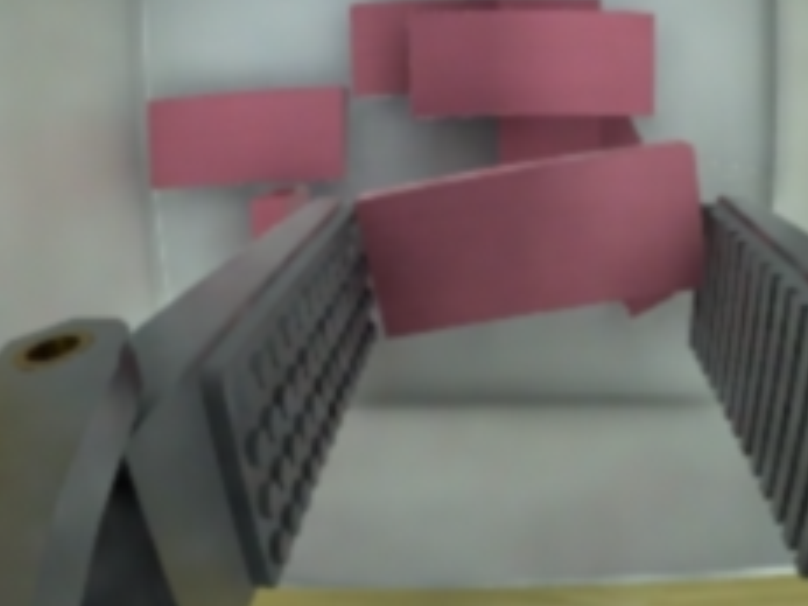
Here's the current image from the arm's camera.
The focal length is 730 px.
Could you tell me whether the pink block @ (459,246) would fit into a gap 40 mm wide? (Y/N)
Y

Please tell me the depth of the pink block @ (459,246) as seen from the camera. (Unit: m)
0.095 m or so.

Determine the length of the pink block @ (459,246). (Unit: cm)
Around 4.5 cm long.

